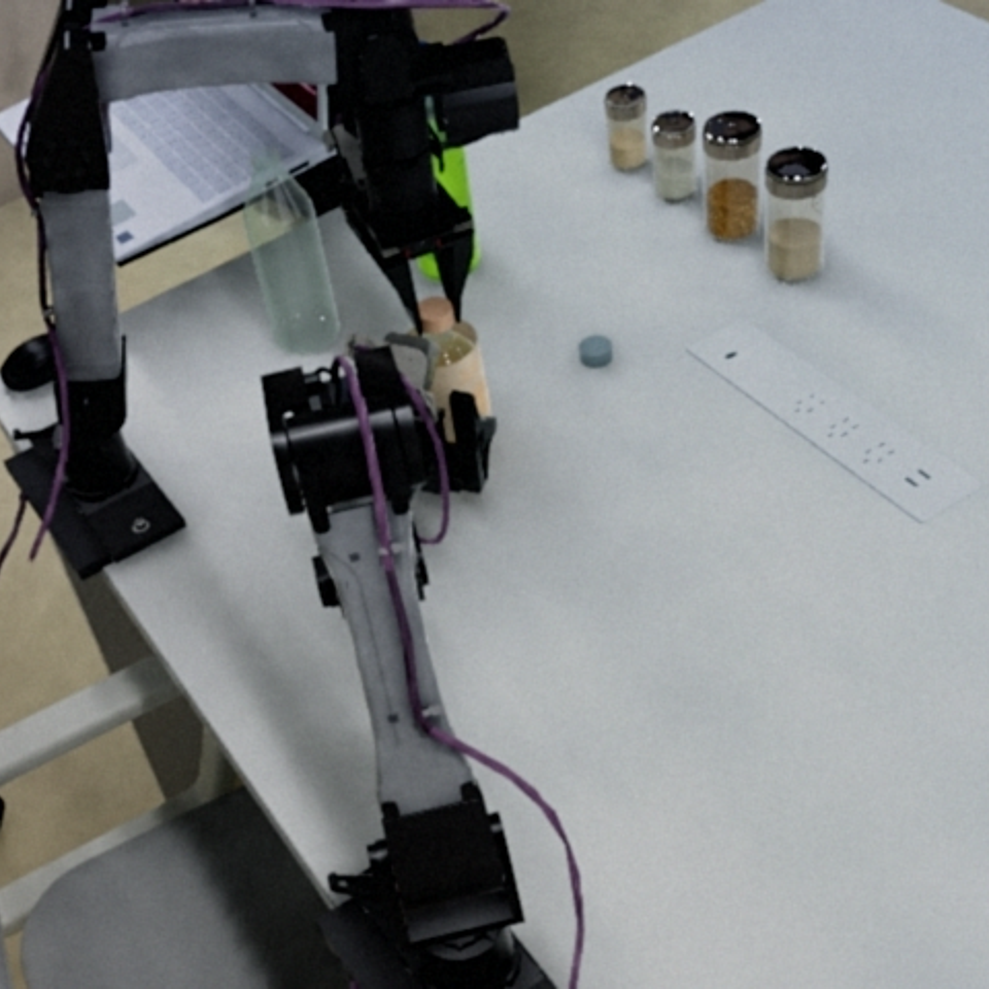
Quick check: width of the water bottle at <289, 268>?
0.07 meters.
How big is the water bottle at <289, 268> along its longest side?
0.21 meters.
